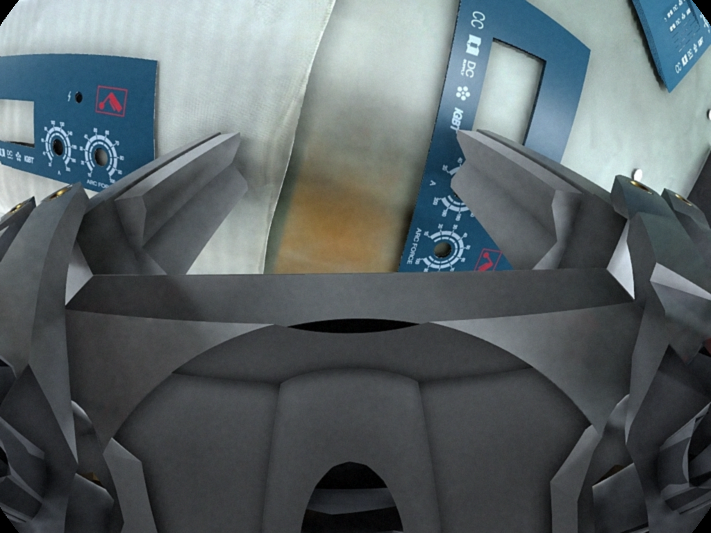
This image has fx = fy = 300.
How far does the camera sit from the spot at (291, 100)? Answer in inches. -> Somewhere near 3.4 inches.
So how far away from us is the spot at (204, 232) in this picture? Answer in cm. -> Roughly 6.7 centimetres.
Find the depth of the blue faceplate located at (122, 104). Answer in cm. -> It's 7.7 centimetres away.
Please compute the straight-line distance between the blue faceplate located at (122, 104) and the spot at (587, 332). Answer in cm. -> About 13.9 centimetres apart.
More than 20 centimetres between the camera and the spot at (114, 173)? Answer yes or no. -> no
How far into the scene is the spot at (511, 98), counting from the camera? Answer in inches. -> 3.7 inches from the camera.
